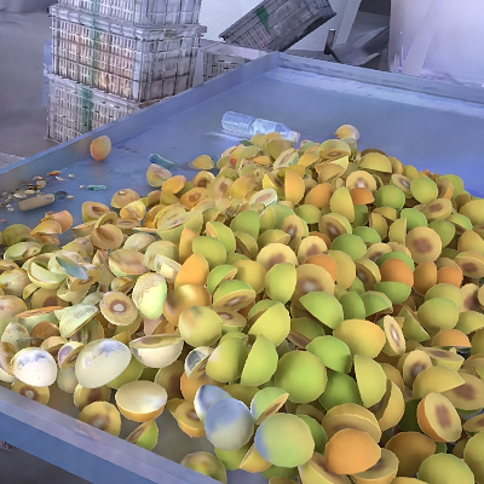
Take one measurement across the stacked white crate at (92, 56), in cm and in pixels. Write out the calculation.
Real size: about 56.2 cm
Edges: (52, 48), (194, 66)
Size in pixels = sqrt((194 - 52)^2 + (66 - 48)^2) = 143 px
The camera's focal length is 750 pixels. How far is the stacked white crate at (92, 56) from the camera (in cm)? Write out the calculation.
Distance from the camera = focal length * real size / size in pixels = 750 * 56.2 / 143 = 294.8 cm
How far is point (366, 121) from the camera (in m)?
2.299
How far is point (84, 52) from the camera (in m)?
2.808
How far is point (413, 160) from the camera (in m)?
1.990
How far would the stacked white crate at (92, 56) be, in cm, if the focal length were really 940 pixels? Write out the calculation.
Distance from the camera = focal length * real size / size in pixels = 940 * 56.2 / 143 = 369.4 cm
